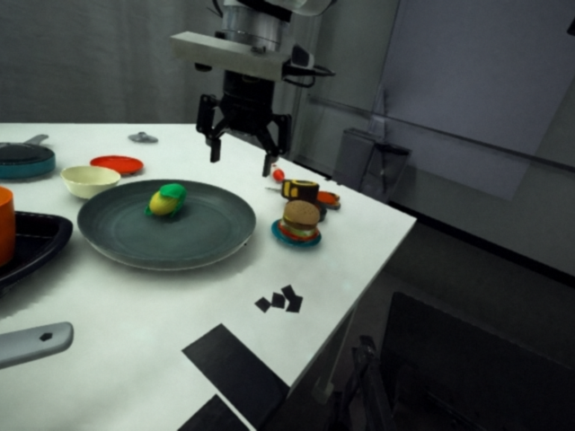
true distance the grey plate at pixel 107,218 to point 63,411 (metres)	0.275
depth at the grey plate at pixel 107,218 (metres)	0.432
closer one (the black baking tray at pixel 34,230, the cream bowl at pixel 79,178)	black baking tray
